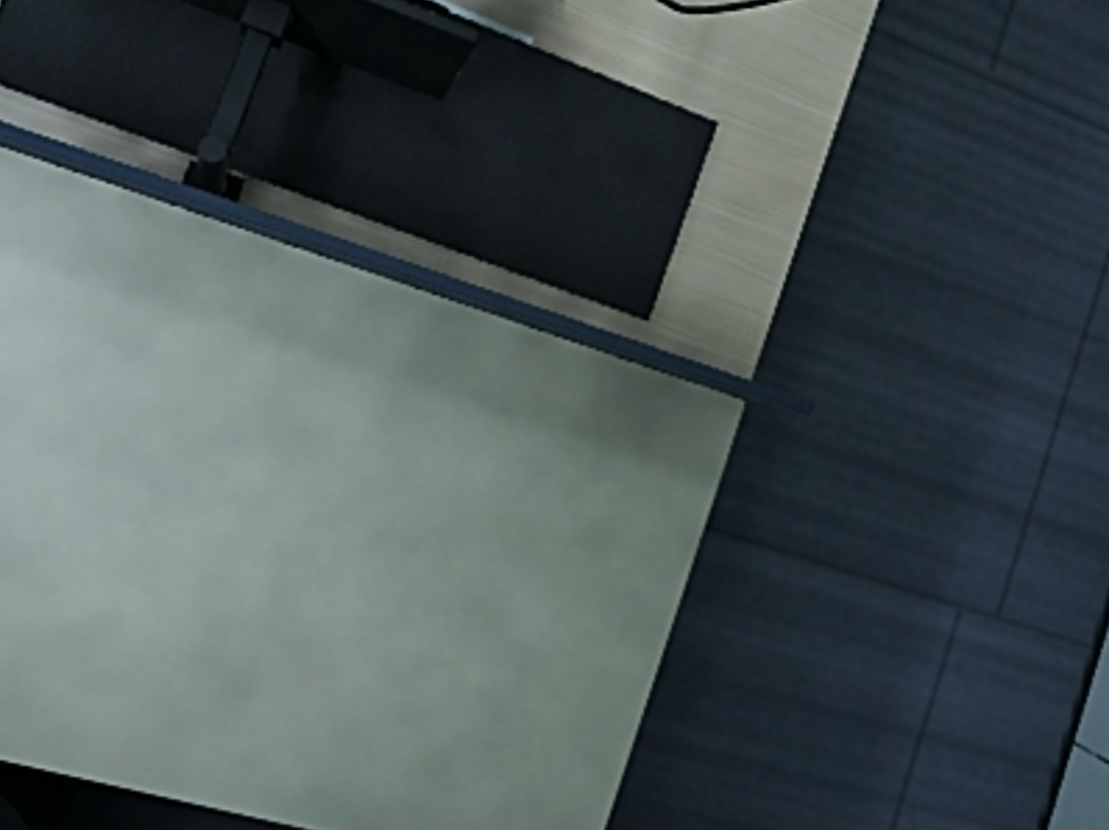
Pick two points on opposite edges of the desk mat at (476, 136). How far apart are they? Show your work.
Actual span ~ 31.5 cm
Opposite edges: (437, 244), (512, 39)
Span in pixels = sqrt((512 - 437)**2 + (244 - 39)**2) = 218 px
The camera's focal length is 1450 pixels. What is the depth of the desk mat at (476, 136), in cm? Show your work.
Distance = focal length * actual span / span in pixels = 1450 * 31.5 / 218 = 209.5 cm
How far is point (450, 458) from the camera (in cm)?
207.3
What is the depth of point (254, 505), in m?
1.993
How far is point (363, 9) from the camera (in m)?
1.771
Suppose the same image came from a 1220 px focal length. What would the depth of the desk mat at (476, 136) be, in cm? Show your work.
Distance = focal length * actual span / span in pixels = 1220 * 31.5 / 218 = 176.3 cm
